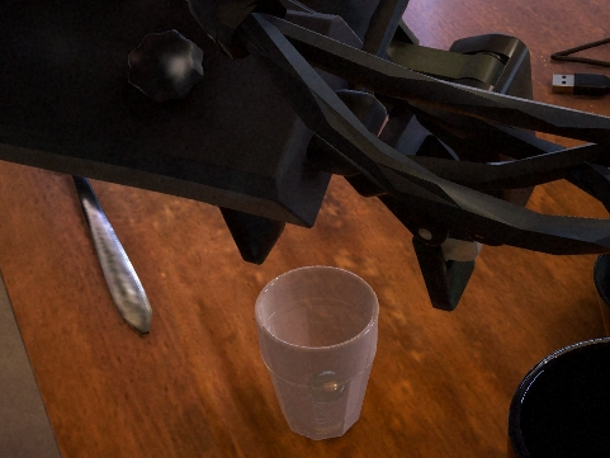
Is the utensil near <136, 298> more remote from the camera than the point at <244, 178>? True or false?

True

Is it the point at <603, 239> or the translucent small cup near <305, 307> that's farther from the camera?

The translucent small cup near <305, 307>

is the point at <55, 333> closer than 1 m to the camera
True or false?

True

Camera distance of the point at <433, 99>?

0.200 m

So how far is the utensil near <136, 298> from the point at <55, 333>?

0.042 m

how far away is the point at <81, 72> from the camera in this shot

0.261 m

Please tell me the depth of the point at <220, 193> as seen from the camera.

0.247 m

How far back from the lens is the point at <187, 69>?

0.243 m

